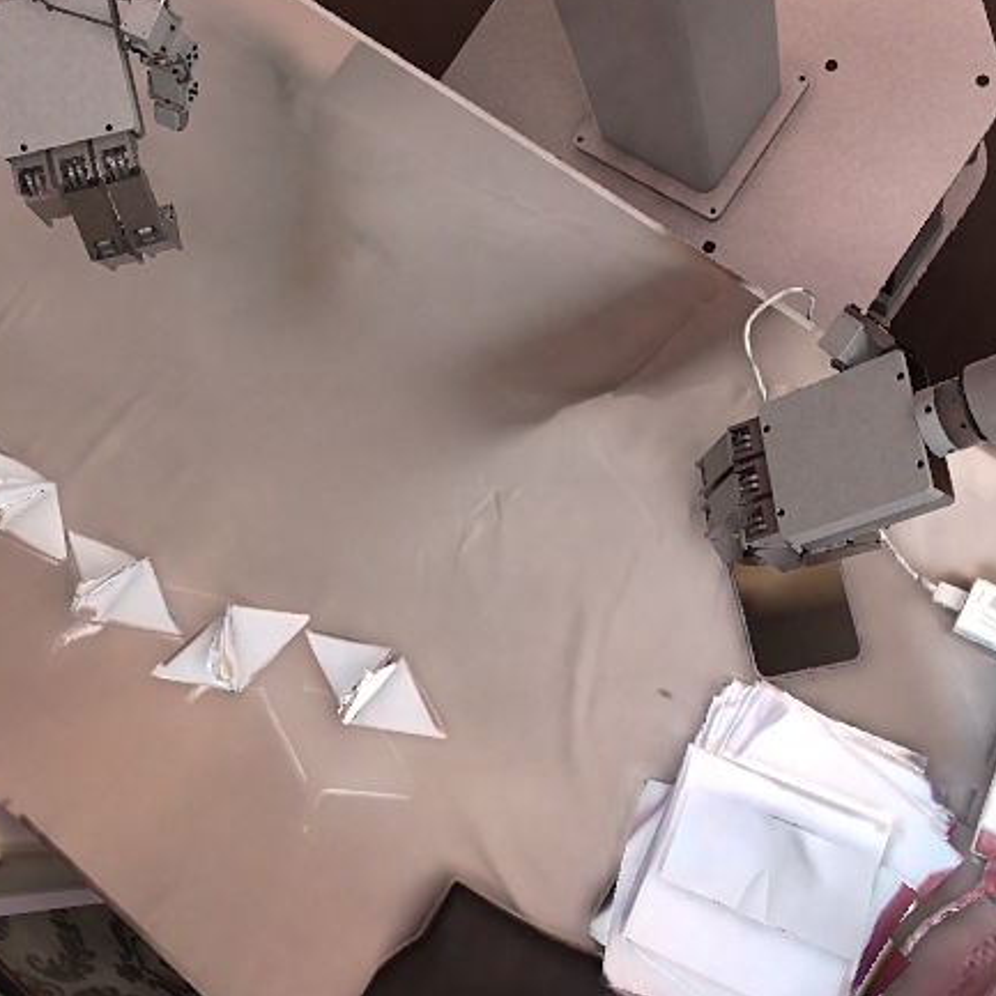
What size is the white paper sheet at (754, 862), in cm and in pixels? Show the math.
Actual span ≈ 13.7 cm
Opposite edges: (676, 829), (869, 910)
Apparent span = √((869 − 676)² + (910 − 829)²) = 209 px
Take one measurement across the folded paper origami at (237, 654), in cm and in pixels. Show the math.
Actual span ≈ 5.9 cm
Opposite edges: (209, 622), (255, 675)
Apparent span = √((255 − 209)² + (675 − 622)²) = 70 px
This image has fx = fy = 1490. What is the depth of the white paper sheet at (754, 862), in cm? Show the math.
Depth = focal length × actual span / apparent span = 1490 × 13.7 / 209 = 97.7 cm
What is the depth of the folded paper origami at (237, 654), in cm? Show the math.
Depth = focal length × actual span / apparent span = 1490 × 5.9 / 70 = 125.6 cm
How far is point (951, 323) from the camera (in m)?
1.80
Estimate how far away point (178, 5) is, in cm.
133.7
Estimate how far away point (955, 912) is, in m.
1.01
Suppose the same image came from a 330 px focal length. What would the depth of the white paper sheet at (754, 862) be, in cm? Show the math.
Depth = focal length × actual span / apparent span = 330 × 13.7 / 209 = 21.6 cm
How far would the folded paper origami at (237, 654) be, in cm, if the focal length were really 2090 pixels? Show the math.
Depth = focal length × actual span / apparent span = 2090 × 5.9 / 70 = 176.2 cm
